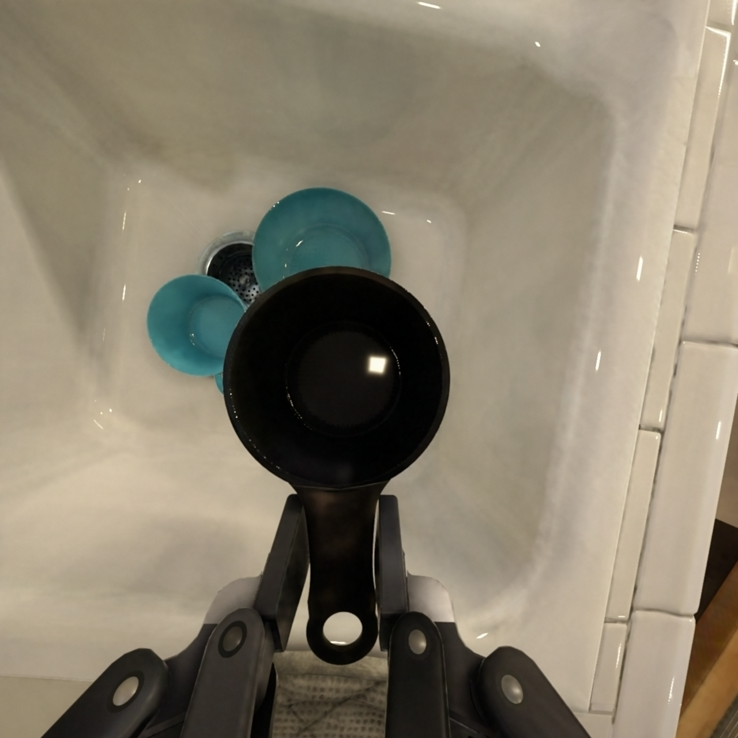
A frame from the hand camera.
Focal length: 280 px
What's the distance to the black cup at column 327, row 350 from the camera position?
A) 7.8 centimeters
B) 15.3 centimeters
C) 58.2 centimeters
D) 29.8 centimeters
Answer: B
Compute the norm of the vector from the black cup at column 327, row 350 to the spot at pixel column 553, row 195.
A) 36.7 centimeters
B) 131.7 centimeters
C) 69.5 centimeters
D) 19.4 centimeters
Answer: D
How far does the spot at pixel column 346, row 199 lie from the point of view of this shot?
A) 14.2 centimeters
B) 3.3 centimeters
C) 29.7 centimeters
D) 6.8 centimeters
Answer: C
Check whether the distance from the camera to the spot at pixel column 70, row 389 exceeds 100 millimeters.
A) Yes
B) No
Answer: A
